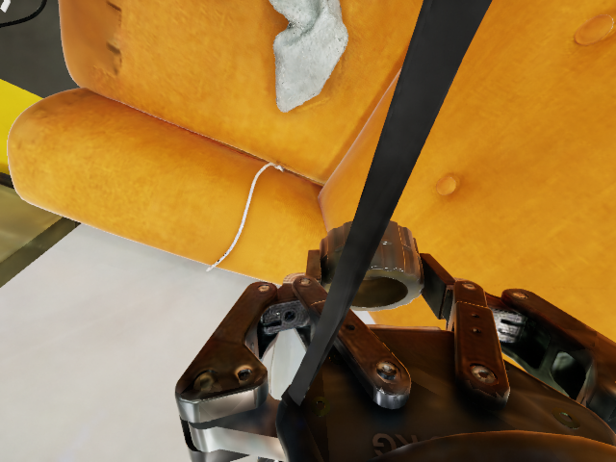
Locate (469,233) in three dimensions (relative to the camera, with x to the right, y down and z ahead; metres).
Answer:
(0.181, 0.003, 0.288)

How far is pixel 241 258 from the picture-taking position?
0.507m

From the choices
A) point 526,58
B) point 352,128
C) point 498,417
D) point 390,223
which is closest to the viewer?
point 498,417

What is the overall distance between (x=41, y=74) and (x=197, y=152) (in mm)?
836

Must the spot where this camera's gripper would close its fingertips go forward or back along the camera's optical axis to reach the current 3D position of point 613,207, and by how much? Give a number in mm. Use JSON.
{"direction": "forward", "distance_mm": 41}

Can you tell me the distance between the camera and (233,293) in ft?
1.899

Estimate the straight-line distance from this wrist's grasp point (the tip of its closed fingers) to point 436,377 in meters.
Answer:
0.096

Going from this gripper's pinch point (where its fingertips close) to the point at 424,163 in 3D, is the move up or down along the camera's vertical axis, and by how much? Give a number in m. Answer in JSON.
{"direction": "up", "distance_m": 0.109}

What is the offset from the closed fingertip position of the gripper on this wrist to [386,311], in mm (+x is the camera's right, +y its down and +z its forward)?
(76, 95, 203)

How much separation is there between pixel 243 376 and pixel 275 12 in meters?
0.481

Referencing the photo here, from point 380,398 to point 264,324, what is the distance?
0.212 feet

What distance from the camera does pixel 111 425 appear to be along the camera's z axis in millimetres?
351

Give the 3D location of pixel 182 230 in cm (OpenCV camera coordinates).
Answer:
(-22.9, -0.1, 46.9)

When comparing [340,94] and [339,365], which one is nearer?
[339,365]

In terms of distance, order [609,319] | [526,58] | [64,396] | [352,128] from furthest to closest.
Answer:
[352,128], [64,396], [526,58], [609,319]

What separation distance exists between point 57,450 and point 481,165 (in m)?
0.606

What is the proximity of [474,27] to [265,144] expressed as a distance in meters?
0.532

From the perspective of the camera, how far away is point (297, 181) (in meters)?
0.578

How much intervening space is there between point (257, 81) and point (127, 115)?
0.247m

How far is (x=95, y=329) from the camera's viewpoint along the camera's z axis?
42.1 centimetres

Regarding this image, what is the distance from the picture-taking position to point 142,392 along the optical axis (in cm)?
39.0

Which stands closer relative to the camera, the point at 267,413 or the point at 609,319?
the point at 267,413

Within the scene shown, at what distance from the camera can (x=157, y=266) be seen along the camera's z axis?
547 mm

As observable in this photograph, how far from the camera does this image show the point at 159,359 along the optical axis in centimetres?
42.9

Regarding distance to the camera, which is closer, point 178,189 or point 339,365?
point 339,365

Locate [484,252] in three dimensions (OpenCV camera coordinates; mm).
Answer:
(191, 23, 277)

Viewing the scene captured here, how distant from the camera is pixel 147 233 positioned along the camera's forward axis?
467 mm
